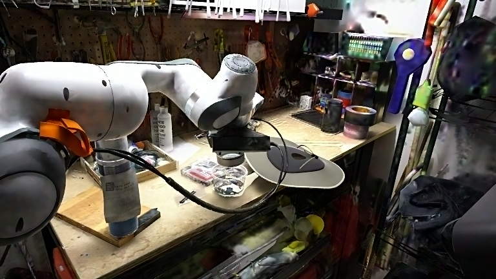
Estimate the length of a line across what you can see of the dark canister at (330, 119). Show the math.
True size ≈ 16.7 cm
Edge pixels: (329, 133), (334, 98)
Size in pixels = sqrt((334 - 329)^2 + (133 - 98)^2) = 35 px
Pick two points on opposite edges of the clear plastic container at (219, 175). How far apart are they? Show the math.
True size ≈ 9.7 cm
Edge pixels: (213, 179), (244, 180)
Size in pixels = sqrt((244 - 213)^2 + (180 - 179)^2) = 31 px
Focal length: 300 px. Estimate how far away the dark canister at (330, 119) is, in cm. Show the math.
Distance = focal length * true size / size in pixels = 300 * 16.7 / 35 = 143.1 cm
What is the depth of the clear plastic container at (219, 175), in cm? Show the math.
Distance = focal length * true size / size in pixels = 300 * 9.7 / 31 = 93.9 cm
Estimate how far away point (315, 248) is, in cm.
100.2
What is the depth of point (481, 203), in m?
0.162
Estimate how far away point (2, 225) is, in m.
0.285
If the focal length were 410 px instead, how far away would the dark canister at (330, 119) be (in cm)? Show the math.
Distance = focal length * true size / size in pixels = 410 * 16.7 / 35 = 195.6 cm
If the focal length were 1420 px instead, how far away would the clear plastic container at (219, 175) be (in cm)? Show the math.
Distance = focal length * true size / size in pixels = 1420 * 9.7 / 31 = 444.3 cm
